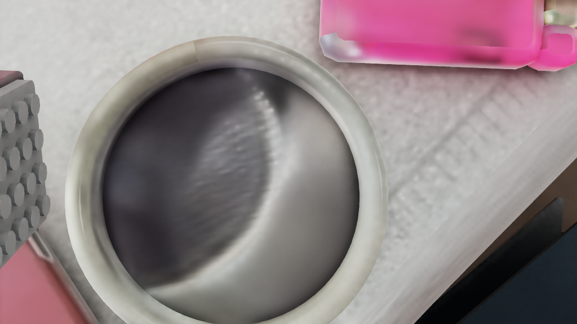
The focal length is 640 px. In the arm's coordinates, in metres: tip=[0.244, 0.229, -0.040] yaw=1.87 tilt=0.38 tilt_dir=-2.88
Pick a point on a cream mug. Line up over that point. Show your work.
Cream mug: pixel (165, 210)
Where the gripper would land: (310, 146)
Error right in the picture ~ -0.030 m
Error up in the picture ~ -0.015 m
Picture right, in the arm's axes = (cos(yaw), sin(yaw)) = (cos(1.87), sin(1.87)) = (-0.295, 0.956)
Picture up, in the arm's axes = (-sin(yaw), cos(yaw)) = (-0.956, -0.295)
Move = error right * picture right + error up * picture up = -0.030 * (-0.295, 0.956) + (-0.015) * (-0.956, -0.295) = (0.023, -0.024) m
New position = tip + move = (0.244, 0.229) + (0.023, -0.024) = (0.267, 0.205) m
Distance to move = sqrt(0.023**2 + (-0.024)**2) = 0.033 m
Lined up before the move (within 0.02 m)? 0.033 >= 0.02, so no
